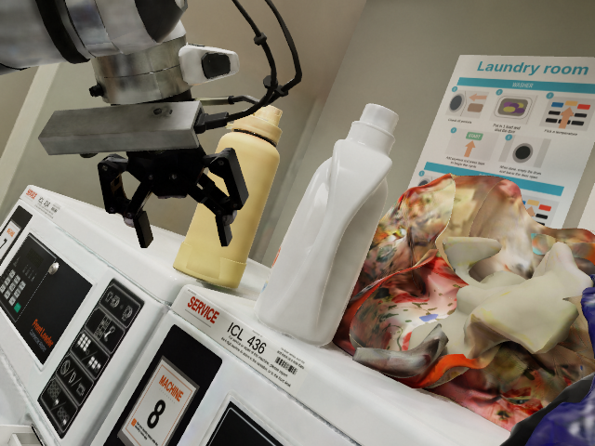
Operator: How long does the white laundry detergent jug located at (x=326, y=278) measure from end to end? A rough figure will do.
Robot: 11 inches
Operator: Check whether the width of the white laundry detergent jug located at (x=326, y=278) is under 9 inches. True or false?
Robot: true
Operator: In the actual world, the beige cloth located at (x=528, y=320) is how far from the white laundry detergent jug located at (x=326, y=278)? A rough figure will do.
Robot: 8 inches
